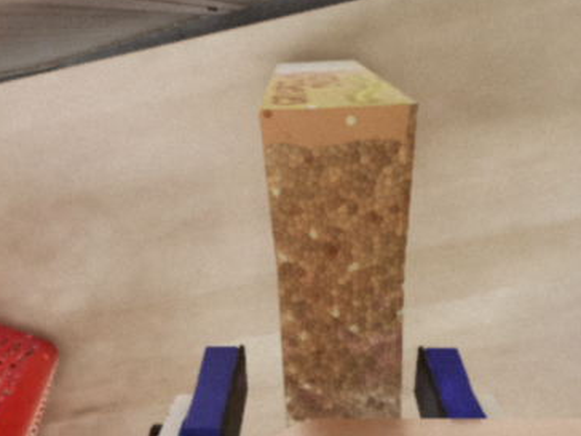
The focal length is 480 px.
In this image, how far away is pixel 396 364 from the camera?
4.97 inches

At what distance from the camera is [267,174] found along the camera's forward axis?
0.11m

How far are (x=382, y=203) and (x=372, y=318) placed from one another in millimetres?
31

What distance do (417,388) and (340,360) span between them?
0.125 ft

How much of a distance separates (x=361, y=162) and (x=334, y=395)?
66 millimetres

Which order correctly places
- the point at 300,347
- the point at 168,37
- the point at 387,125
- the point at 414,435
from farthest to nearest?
the point at 168,37, the point at 300,347, the point at 387,125, the point at 414,435

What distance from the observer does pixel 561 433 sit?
0.226 feet

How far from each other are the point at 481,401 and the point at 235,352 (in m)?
0.07

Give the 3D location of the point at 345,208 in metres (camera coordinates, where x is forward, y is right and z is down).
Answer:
(0.109, 0.013, -0.002)

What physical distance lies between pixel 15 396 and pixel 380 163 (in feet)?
0.71

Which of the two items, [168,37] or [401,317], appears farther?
[168,37]

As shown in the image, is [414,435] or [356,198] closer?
[414,435]

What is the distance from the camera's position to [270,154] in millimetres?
107

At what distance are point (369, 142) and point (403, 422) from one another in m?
0.06

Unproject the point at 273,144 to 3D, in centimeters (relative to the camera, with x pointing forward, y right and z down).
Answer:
(10.6, -0.4, -1.6)

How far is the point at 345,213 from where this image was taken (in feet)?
0.36

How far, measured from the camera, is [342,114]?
0.10 metres

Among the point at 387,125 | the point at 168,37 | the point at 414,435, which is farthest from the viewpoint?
the point at 168,37

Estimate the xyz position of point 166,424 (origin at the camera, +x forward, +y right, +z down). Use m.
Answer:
(0.124, -0.031, 0.052)

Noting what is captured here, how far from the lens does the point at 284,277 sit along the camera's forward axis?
0.12 metres

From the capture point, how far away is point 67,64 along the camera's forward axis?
3.218 ft

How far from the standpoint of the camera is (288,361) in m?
0.13

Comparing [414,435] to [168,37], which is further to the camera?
[168,37]
